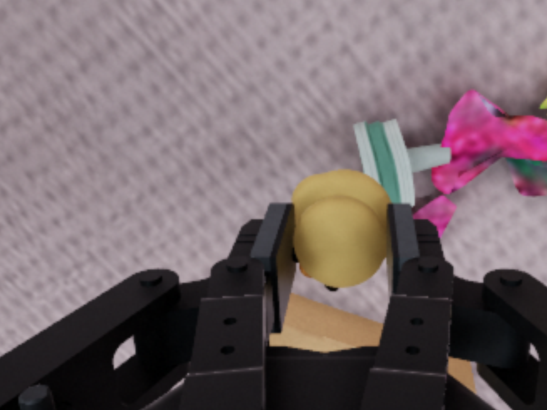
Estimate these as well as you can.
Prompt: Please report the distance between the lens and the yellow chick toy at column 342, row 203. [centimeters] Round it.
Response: 18 cm

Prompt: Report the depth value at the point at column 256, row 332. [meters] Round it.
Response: 0.12 m

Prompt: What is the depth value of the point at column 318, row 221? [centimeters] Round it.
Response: 18 cm

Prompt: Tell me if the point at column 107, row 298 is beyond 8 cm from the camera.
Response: yes

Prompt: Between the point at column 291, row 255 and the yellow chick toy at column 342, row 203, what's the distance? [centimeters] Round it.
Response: 2 cm

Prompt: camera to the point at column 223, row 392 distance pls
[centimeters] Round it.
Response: 10 cm

